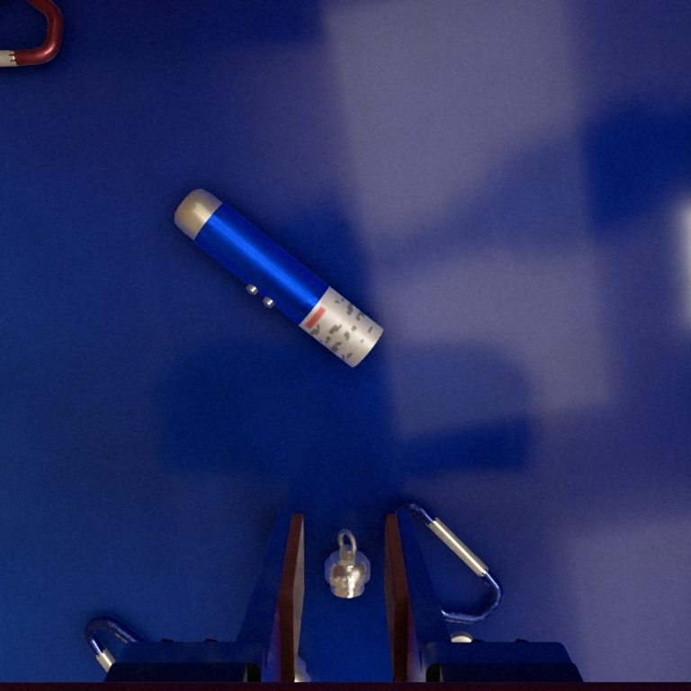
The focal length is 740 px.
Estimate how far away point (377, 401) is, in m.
0.211
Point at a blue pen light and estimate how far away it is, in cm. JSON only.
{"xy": [328, 321], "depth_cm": 19.2}
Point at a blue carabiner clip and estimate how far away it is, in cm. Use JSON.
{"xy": [416, 507], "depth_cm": 21.4}
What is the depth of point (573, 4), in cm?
18.9
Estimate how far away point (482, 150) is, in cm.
19.7
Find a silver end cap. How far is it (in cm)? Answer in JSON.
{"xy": [342, 564], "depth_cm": 21.0}
